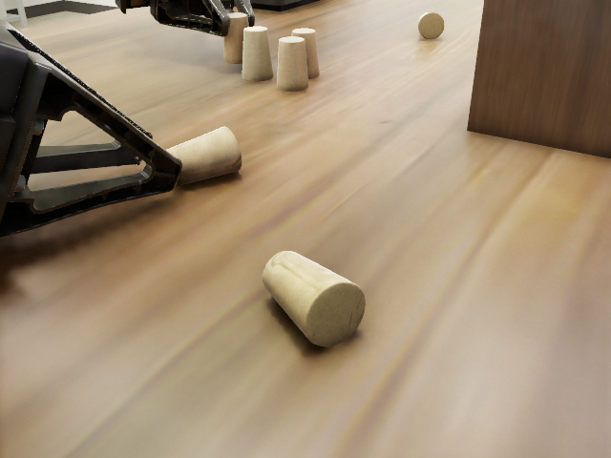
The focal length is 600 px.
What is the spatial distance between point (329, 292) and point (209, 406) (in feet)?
0.144

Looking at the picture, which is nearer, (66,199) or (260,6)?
(66,199)

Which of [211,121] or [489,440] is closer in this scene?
[489,440]

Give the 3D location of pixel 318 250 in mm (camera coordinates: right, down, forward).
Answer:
(5, 8, 220)

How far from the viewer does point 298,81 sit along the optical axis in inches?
15.00

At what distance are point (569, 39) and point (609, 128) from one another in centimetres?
4.6

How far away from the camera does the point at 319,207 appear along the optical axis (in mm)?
249

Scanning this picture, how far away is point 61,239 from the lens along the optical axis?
229 mm

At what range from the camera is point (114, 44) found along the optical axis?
0.502 m

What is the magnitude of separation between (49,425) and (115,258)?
0.077m

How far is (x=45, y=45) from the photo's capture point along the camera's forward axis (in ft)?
1.645

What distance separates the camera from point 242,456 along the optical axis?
0.142m

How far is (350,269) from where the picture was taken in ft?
0.687

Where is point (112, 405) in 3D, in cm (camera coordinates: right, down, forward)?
(-5.0, 4.6, 15.6)

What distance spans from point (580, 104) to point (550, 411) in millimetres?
183

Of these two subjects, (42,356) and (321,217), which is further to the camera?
(321,217)

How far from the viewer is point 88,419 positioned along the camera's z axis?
15.2cm
